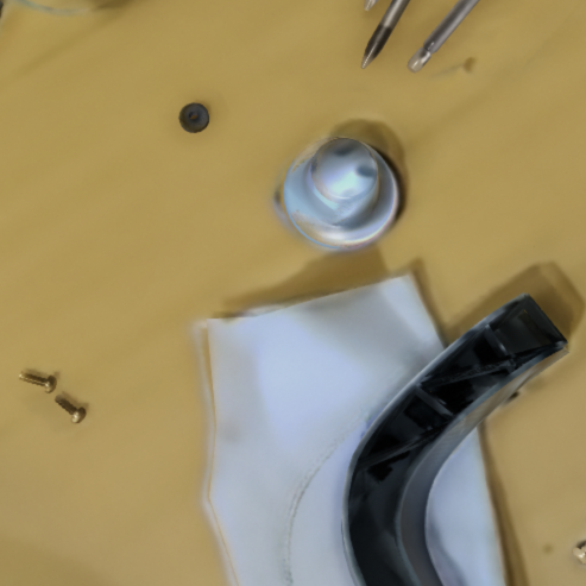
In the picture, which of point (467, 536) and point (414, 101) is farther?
point (414, 101)

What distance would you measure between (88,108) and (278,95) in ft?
0.190

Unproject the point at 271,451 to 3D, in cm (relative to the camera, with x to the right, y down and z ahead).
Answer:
(-0.6, 4.5, 45.8)

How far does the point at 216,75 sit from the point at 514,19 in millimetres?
93

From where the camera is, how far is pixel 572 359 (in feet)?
1.520

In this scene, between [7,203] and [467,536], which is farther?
[7,203]

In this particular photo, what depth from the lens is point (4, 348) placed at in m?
0.473

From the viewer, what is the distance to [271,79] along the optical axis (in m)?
0.494

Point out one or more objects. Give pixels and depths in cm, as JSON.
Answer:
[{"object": "black carry handle", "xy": [423, 435], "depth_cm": 43.4}, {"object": "thin silver metal rod", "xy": [443, 30], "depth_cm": 49.1}, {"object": "silver knob", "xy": [354, 209], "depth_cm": 46.8}]

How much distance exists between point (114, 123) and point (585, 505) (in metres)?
0.181

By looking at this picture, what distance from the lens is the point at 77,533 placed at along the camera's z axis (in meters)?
0.456

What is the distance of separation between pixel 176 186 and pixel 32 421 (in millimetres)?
82

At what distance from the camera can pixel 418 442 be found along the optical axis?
44.0cm

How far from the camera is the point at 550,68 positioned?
49.1 cm

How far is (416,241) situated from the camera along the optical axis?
476 mm

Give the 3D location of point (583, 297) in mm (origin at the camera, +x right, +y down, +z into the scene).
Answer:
(85, 1, 469)

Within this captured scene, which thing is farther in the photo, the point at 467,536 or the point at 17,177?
the point at 17,177

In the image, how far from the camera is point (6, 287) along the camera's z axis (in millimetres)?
479
